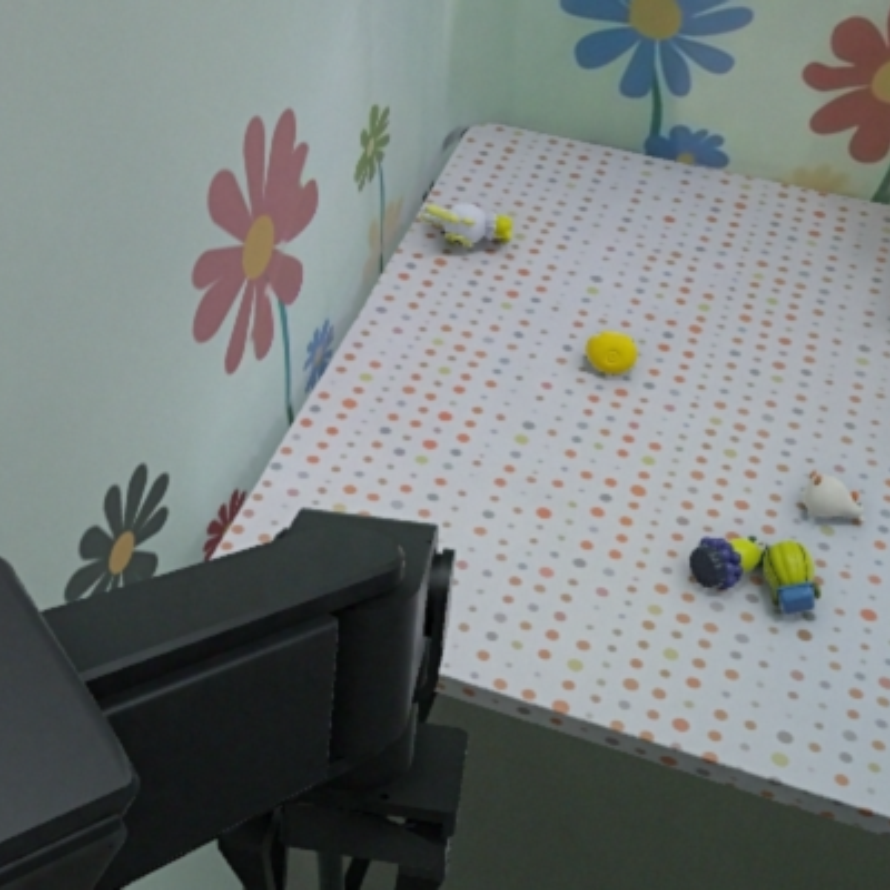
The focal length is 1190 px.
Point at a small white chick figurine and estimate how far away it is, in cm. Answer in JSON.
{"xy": [819, 490], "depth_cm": 78.8}
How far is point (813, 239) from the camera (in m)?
1.023
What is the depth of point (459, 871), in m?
1.393
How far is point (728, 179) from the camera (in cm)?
108.5
